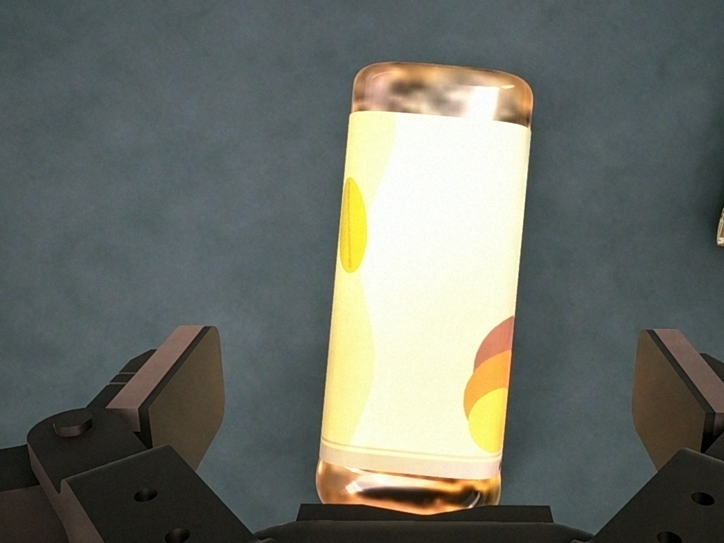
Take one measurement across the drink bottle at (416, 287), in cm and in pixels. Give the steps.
Physical span ≈ 5.6 cm
Opposite edges: (334, 280), (516, 297)
Apparent span = sqrt((516 - 334)^2 + (297 - 280)^2) = 183 px
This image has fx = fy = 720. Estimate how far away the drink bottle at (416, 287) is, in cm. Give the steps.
Distance = focal length * physical span / apparent span = 720 * 5.6 / 183 = 22.0 cm
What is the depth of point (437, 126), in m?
0.218
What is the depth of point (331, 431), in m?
0.222
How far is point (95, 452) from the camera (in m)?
0.097
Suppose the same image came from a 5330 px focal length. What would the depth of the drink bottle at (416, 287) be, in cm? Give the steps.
Distance = focal length * physical span / apparent span = 5330 * 5.6 / 183 = 163.1 cm
